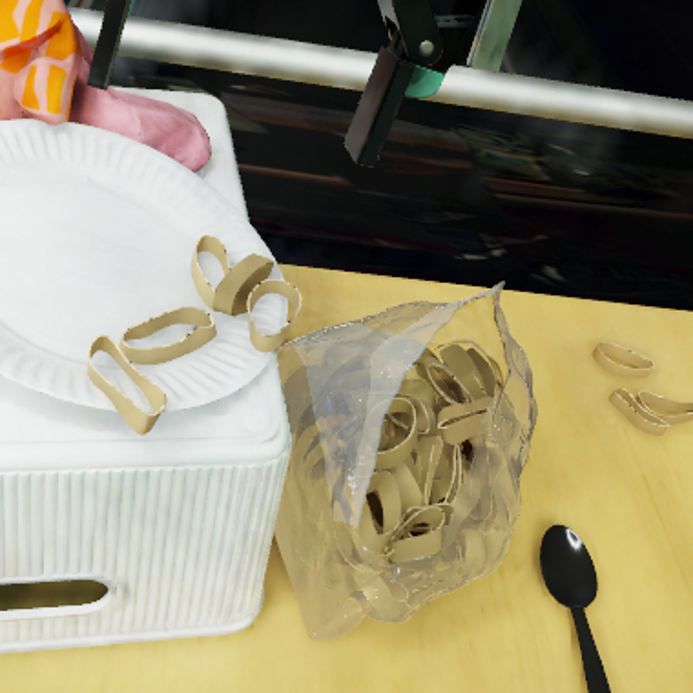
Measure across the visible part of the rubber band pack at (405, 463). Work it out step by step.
Real size ≈ 15.5 cm
Endpoints: (367, 315), (440, 596)
Size in the image = √((440 - 367)² + (596 - 315)²) = 290 px
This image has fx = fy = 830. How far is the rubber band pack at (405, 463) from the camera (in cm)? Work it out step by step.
Distance = focal length × real size / size in the image = 830 × 15.5 / 290 = 44.4 cm
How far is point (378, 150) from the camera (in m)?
0.28
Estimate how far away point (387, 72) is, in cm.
27.7
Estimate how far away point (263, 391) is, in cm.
44.4
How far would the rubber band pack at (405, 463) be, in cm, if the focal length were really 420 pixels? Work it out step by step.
Distance = focal length × real size / size in the image = 420 × 15.5 / 290 = 22.4 cm
